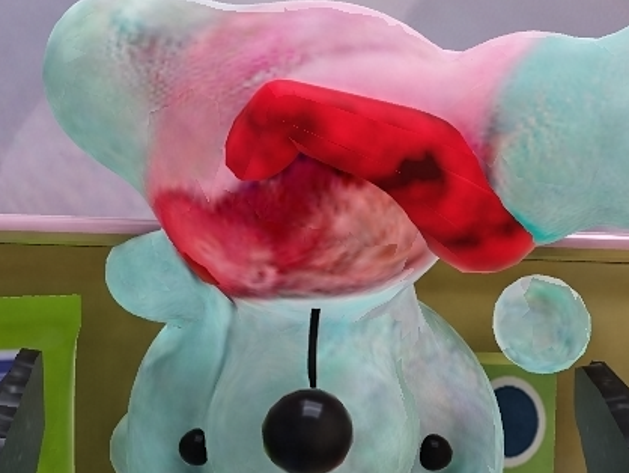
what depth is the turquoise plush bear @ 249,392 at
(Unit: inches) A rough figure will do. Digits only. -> 5
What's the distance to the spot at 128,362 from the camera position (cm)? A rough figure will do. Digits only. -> 21
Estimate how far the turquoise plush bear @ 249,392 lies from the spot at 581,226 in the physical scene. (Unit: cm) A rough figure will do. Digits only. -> 4
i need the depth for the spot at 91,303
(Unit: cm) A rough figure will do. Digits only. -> 21
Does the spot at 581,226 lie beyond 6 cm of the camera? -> yes
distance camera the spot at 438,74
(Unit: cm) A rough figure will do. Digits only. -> 12
